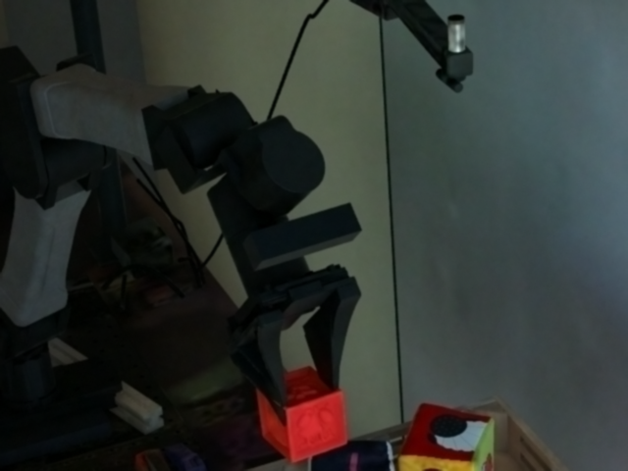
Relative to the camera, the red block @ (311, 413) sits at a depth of 1.48 m.
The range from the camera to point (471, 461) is 1.67 m.
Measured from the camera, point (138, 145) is 1.53 m away.
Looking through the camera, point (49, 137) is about 1.67 m away.
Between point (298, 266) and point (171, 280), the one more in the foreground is point (298, 266).
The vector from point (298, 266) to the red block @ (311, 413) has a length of 0.13 m.
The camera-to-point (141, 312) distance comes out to 2.20 m.
